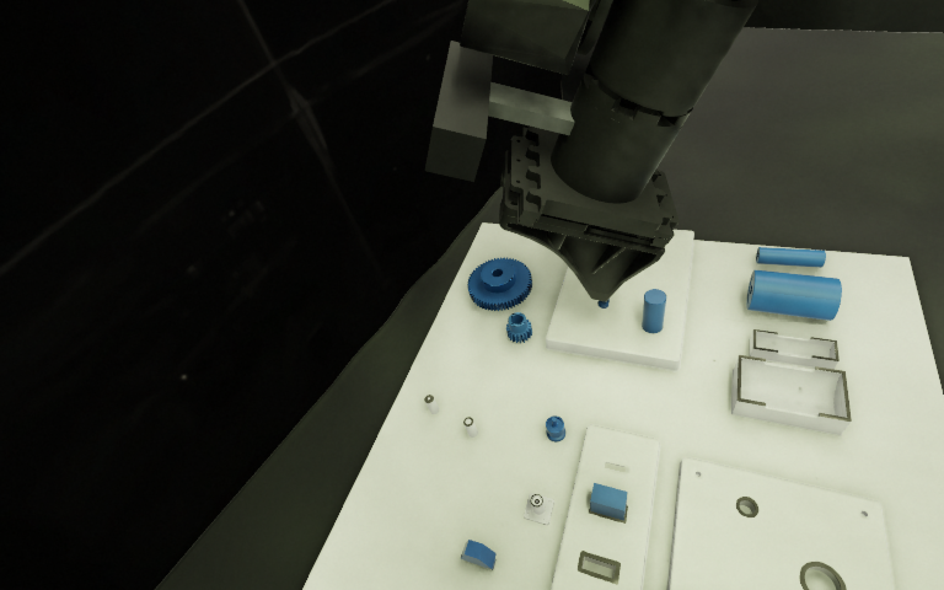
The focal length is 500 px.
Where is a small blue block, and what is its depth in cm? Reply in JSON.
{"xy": [472, 552], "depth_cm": 30.7}
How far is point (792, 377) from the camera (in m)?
0.357
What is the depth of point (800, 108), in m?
0.590
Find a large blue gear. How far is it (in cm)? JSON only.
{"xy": [491, 282], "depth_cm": 46.5}
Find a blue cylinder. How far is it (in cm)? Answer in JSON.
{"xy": [654, 298], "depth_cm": 37.8}
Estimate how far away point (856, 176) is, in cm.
49.9
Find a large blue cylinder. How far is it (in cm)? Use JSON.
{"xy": [802, 298], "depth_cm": 37.8}
